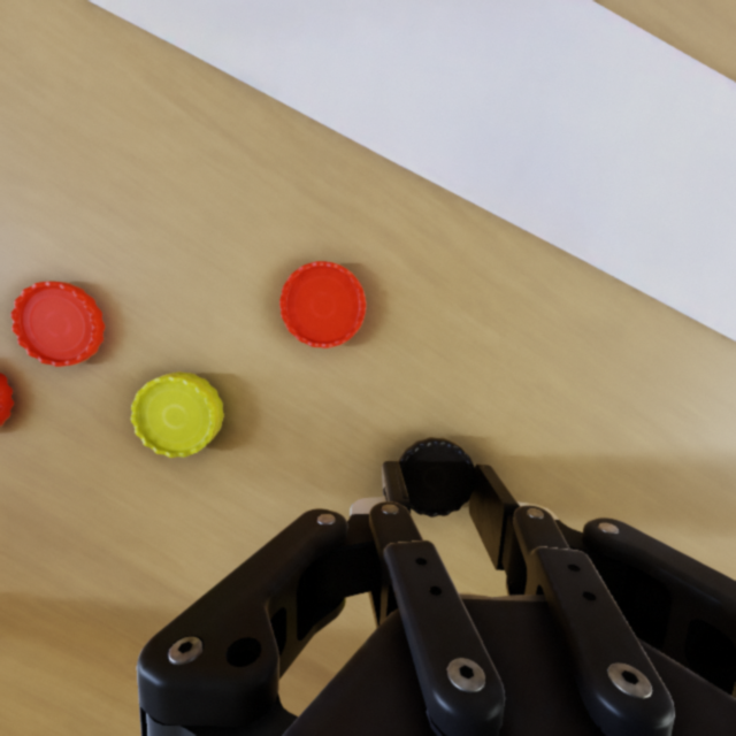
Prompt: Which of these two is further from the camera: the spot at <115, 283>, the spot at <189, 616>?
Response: The spot at <115, 283>

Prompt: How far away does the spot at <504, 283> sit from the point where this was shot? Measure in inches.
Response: 6.2 in

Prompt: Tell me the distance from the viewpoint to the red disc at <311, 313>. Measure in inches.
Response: 6.1 in

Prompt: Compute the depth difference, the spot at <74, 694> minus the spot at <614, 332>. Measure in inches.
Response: 1.3 in

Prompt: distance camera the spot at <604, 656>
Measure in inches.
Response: 2.7 in

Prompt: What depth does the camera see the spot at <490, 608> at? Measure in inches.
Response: 3.4 in

